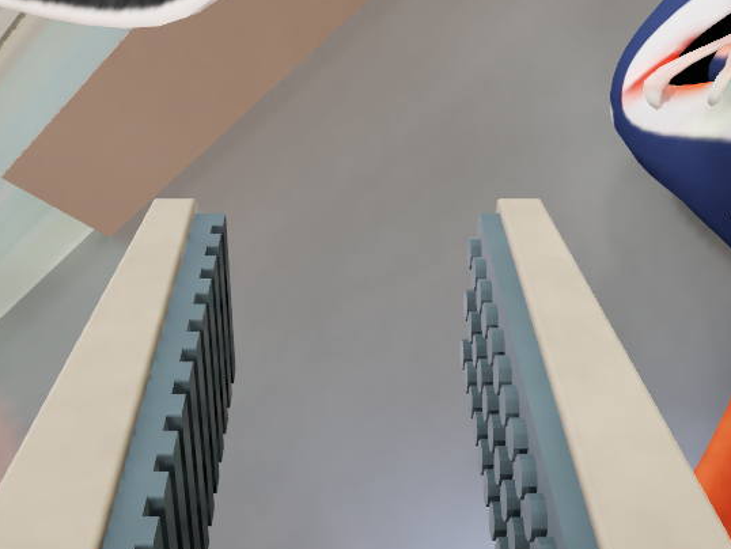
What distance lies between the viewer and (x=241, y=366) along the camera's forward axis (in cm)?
61.1

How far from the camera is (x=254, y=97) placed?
2.657 ft

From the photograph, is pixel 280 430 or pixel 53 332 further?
pixel 53 332

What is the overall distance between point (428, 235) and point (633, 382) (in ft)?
1.456

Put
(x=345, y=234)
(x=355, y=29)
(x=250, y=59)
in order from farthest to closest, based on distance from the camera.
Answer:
(x=250, y=59) → (x=355, y=29) → (x=345, y=234)

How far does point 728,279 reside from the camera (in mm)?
354

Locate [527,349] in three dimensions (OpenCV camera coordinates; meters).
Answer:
(0.013, 0.006, 0.080)

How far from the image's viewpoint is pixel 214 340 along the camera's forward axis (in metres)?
0.091

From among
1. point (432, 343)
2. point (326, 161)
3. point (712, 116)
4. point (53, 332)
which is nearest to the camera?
point (712, 116)

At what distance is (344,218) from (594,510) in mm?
538

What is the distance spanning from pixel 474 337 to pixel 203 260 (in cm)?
2.6

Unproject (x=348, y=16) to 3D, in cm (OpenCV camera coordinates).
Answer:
(-1.2, -18.9, 74.6)

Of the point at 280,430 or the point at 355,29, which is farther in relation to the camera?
the point at 355,29

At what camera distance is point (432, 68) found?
603 mm

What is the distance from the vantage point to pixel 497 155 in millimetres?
504

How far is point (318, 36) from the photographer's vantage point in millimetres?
760

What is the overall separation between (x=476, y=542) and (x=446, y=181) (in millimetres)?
207

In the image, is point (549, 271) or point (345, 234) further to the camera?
point (345, 234)

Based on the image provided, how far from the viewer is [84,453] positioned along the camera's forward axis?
67 mm

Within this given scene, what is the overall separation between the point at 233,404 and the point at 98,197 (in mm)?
383

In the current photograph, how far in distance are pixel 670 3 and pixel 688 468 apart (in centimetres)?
30.2

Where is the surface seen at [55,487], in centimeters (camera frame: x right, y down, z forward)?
(-2.0, 1.4, 6.4)

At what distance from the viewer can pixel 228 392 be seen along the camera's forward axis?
4.04 inches
